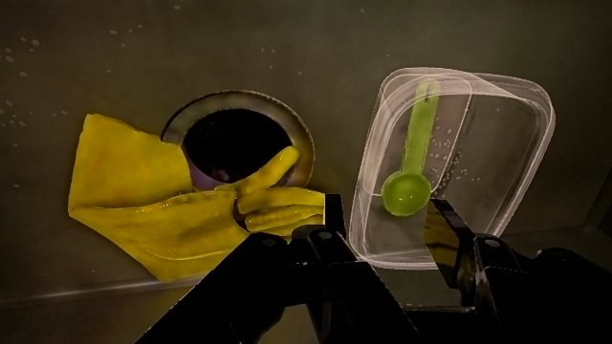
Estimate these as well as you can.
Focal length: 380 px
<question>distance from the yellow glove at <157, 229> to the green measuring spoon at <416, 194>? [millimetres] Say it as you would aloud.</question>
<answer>Two hundred twenty millimetres</answer>
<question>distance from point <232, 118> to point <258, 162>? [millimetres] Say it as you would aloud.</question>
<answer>Fifty-one millimetres</answer>
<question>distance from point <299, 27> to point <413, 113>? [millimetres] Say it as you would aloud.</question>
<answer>One hundred six millimetres</answer>
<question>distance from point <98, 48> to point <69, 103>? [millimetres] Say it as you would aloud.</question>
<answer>Forty-eight millimetres</answer>
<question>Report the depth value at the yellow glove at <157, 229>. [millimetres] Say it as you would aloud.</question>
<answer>Three hundred four millimetres</answer>
